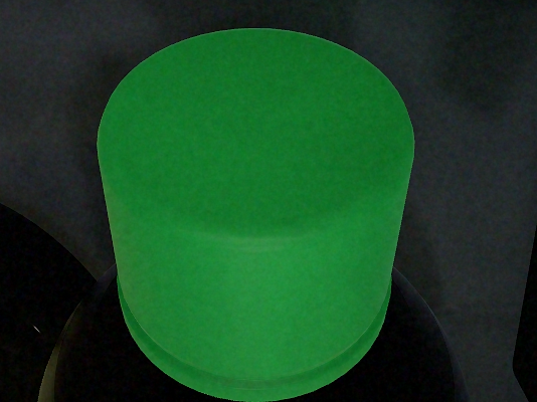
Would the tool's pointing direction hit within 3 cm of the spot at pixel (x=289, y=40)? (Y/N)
Y.
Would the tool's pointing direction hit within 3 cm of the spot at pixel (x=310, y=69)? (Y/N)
Y.
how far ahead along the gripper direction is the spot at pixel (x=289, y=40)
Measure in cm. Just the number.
1.5
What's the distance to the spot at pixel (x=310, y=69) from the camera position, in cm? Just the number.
7.1
